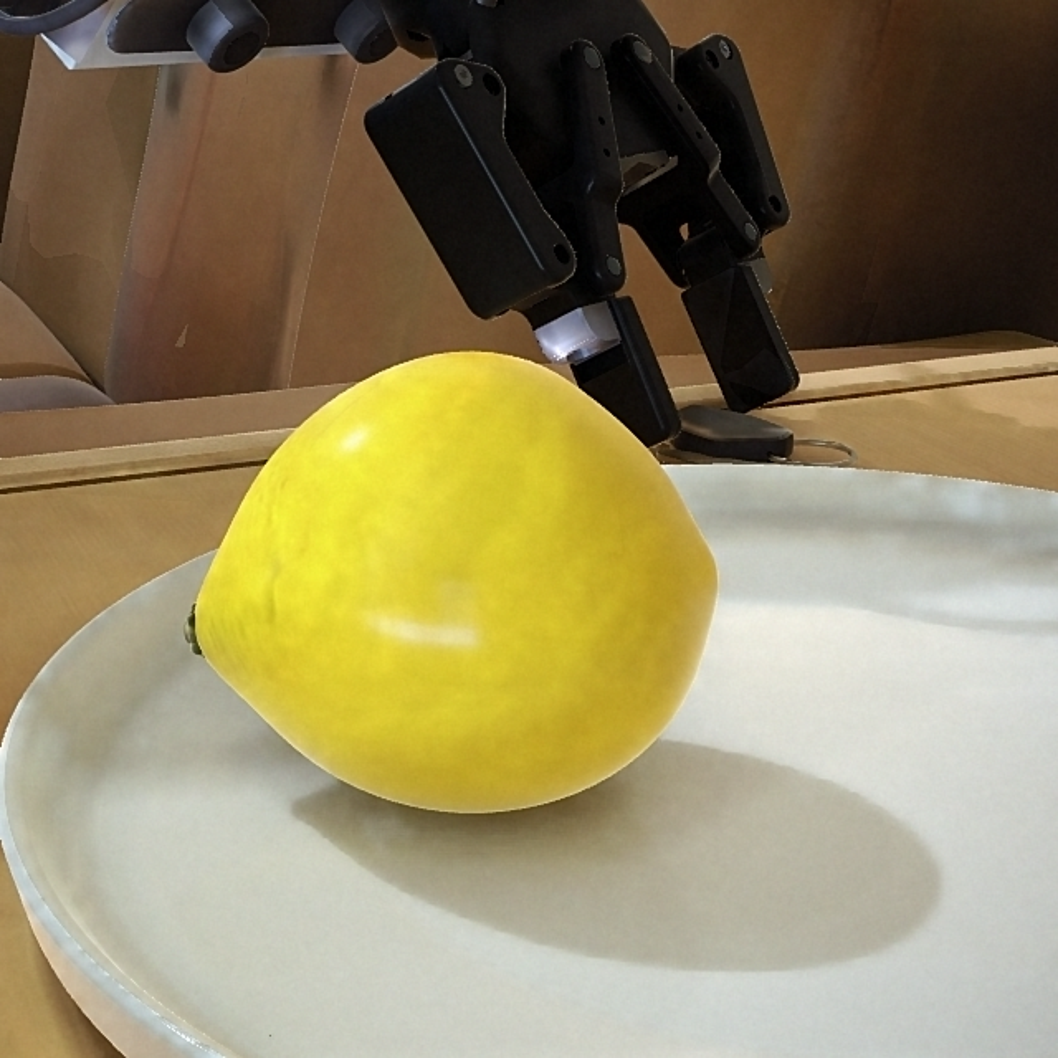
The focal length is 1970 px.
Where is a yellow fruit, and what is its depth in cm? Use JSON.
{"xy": [503, 586], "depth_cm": 28.2}
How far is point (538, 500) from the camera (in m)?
0.287
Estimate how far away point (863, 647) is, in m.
0.384
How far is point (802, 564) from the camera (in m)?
0.422
